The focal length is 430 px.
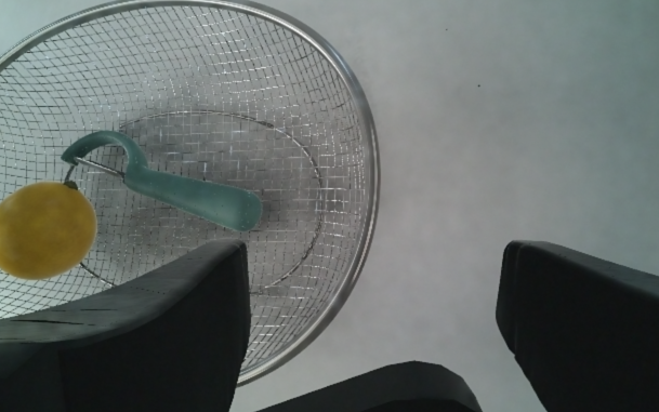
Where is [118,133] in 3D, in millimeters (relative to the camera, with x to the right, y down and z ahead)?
(-144, -49, 293)

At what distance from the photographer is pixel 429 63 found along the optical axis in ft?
0.817

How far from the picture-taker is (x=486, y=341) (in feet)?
0.711

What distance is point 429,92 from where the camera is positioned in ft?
0.809

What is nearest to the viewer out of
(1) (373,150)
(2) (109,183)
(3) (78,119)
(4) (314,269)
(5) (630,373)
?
(5) (630,373)

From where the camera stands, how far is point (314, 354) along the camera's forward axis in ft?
0.810

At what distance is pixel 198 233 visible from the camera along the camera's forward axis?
10.94 inches

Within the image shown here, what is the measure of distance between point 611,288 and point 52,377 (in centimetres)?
6.9

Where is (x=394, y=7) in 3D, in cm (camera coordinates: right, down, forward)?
(3.9, -12.0, 26.2)

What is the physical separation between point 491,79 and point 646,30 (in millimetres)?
72

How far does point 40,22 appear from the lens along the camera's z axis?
381 millimetres

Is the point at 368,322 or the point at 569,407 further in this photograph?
the point at 368,322

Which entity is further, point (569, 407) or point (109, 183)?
point (109, 183)

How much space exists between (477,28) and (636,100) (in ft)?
0.285

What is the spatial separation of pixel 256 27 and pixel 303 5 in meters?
0.036

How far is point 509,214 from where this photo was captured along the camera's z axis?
222mm

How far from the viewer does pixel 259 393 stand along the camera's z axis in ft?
0.837
